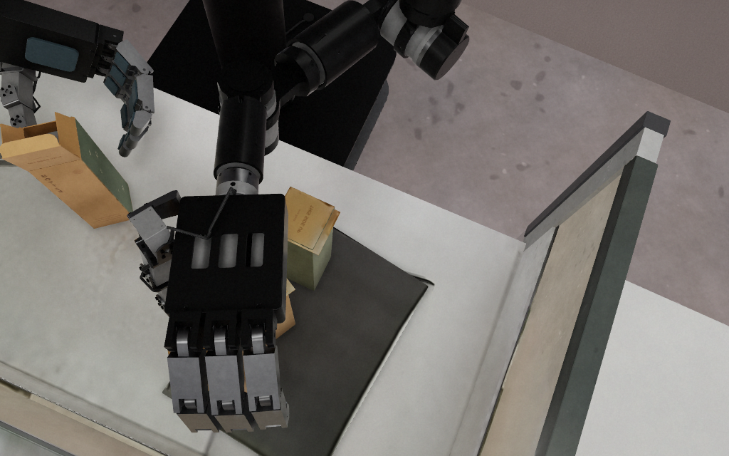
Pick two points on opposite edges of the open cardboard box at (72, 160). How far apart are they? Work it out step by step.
Physical size ≈ 8.8 cm
Endpoints: (50, 190), (91, 137)
Apparent size = √((91 - 50)² + (190 - 137)²) = 67 px
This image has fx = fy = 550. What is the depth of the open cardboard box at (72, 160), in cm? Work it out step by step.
Depth = focal length · physical size / apparent size = 550 · 8.8 / 67 = 72.2 cm
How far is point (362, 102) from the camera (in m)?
1.381
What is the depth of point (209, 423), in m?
0.506
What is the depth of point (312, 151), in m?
1.324
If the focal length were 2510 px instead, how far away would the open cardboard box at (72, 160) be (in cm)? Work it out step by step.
Depth = focal length · physical size / apparent size = 2510 · 8.8 / 67 = 329.7 cm
